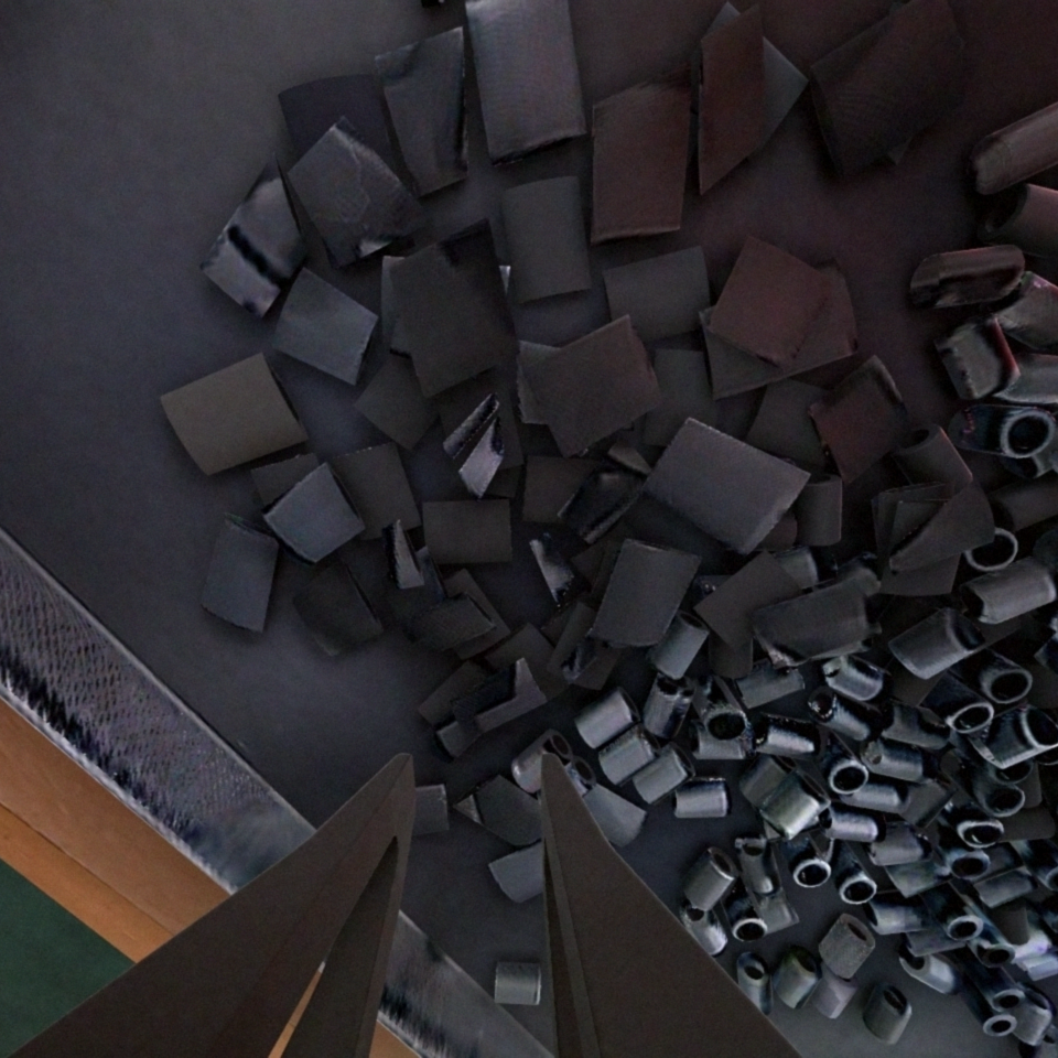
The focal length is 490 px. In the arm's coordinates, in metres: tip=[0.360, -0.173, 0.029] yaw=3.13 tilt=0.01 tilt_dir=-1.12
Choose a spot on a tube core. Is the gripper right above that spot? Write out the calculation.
Tube core: at (997, 150)
Where the gripper would land: (494, 641)
Error right in the picture ≈ 0.125 m
Error up in the picture ≈ 0.135 m
Picture right, in the arm's axes = (cos(yaw), sin(yaw)) = (cos(3.13), sin(3.13)) = (-1.000, 0.012)
Picture up, in the arm's axes = (-sin(yaw), cos(yaw)) = (-0.012, -1.000)
Move = error right × picture right + error up × picture up = 0.125 × (-1.000, 0.012) + 0.135 × (-0.012, -1.000) = (-0.127, -0.134) m
Goal = tip + move = (0.360, -0.173) + (-0.127, -0.134) = (0.233, -0.307) m
Distance to move = √((-0.127)² + (-0.134)²) = 0.185 m
Lined up (within 0.02 m)? 0.185 ≥ 0.02, so no
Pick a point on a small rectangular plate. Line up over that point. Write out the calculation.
Small rectangular plate: at (589, 501)
Where the gripper would land: (494, 641)
Error right in the picture ≈ 0.027 m
Error up in the picture ≈ 0.047 m
Picture right, in the arm's axes = (cos(yaw), sin(yaw)) = (cos(3.13), sin(3.13)) = (-1.000, 0.012)
Picture up, in the arm's axes = (-sin(yaw), cos(yaw)) = (-0.012, -1.000)
Move = error right × picture right + error up × picture up = 0.027 × (-1.000, 0.012) + 0.047 × (-0.012, -1.000) = (-0.028, -0.047) m
Goal = tip + move = (0.360, -0.173) + (-0.028, -0.047) = (0.332, -0.220) m
Distance to move = √((-0.028)² + (-0.047)²) = 0.055 m
Lined up to begin with (within 0.02 m)? 0.055 ≥ 0.02, so no
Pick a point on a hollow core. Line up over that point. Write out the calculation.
Hollow core: at (886, 1025)
Where the gripper would land: (494, 641)
Error right in the picture ≈ 0.160 m
Error up in the picture ≈ -0.175 m
Picture right, in the arm's axes = (cos(yaw), sin(yaw)) = (cos(3.13), sin(3.13)) = (-1.000, 0.012)
Picture up, in the arm's axes = (-sin(yaw), cos(yaw)) = (-0.012, -1.000)
Move = error right × picture right + error up × picture up = 0.160 × (-1.000, 0.012) + (-0.175) × (-0.012, -1.000) = (-0.158, 0.177) m
Goal = tip + move = (0.360, -0.173) + (-0.158, 0.177) = (0.202, 0.004) m
Distance to move = √((-0.158)² + 0.177²) = 0.237 m
Lined up to begin with (within 0.02 m)? 0.237 ≥ 0.02, so no
